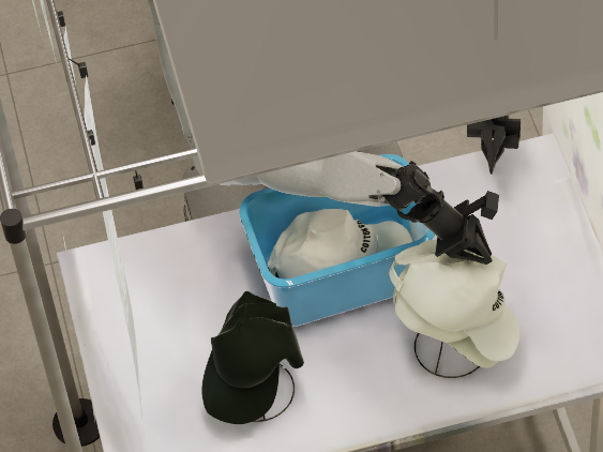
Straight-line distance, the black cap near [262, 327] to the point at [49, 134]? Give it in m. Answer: 1.7
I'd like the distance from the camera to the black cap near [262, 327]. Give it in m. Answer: 4.1
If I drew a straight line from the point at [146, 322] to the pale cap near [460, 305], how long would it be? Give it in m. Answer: 0.7
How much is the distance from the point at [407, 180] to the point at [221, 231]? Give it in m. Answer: 0.6
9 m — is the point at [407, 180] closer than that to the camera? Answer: yes
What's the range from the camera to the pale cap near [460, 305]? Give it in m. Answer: 4.1
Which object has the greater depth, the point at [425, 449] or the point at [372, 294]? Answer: point at [425, 449]
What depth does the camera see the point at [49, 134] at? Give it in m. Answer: 5.6
